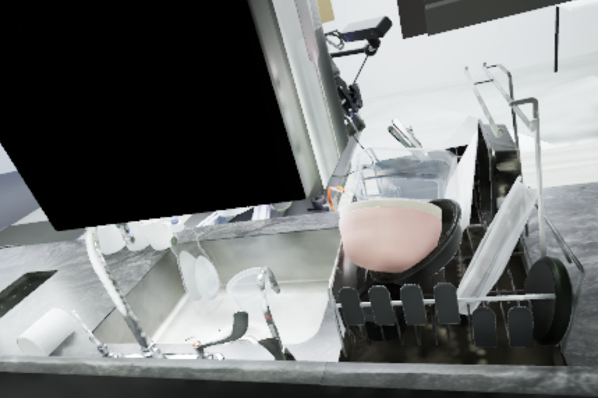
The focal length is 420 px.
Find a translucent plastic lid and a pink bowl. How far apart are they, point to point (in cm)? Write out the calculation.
Translucent plastic lid: pixel (498, 249), depth ≈ 47.1 cm
Pink bowl: pixel (371, 227), depth ≈ 56.9 cm
Offset across the image ≈ 12.8 cm
Depth offset = 56.9 - 47.1 = 9.8 cm
Total distance = √(offset across the image² + depth offset²) = √(12.8² + 9.8²) = 16.1 cm
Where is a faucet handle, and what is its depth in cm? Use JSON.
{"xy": [241, 320], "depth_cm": 66.3}
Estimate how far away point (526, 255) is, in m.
0.659
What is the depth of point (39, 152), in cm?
44.2
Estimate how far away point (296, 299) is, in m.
1.065
